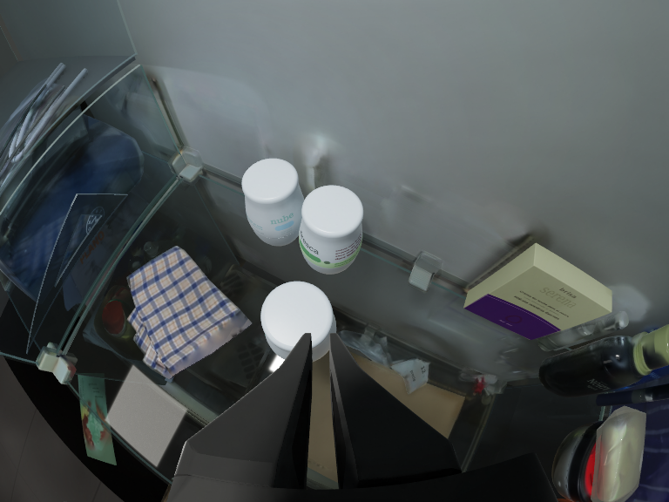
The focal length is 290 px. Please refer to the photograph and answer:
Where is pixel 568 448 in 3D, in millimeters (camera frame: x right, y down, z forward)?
(230, 194, 177)

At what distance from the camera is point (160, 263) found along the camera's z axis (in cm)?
26.0

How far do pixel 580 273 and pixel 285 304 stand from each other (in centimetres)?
21.8

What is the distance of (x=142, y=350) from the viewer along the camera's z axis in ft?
0.76

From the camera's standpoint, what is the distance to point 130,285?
247mm

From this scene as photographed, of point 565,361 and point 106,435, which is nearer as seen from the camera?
point 565,361

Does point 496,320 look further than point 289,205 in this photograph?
Yes

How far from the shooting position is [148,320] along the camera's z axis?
0.787ft

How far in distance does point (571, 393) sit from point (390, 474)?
30.7 cm

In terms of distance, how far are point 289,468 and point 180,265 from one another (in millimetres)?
256

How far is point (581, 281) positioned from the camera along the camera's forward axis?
16.4 cm

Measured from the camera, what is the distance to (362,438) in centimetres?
4.9

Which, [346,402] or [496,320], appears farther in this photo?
[496,320]

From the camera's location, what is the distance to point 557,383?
21.1 cm

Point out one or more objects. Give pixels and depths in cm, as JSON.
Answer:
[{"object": "white roll-on bottle", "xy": [339, 216], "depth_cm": 21.1}, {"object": "blue checked cloth", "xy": [177, 331], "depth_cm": 23.9}, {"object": "black bottle", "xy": [616, 363], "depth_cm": 14.9}, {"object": "wrapped cream soap", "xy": [612, 430], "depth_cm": 13.8}]

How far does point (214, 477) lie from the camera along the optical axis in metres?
0.04

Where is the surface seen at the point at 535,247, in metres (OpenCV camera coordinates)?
(0.142, -0.002, 0.175)

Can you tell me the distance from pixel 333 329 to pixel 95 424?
0.63 meters
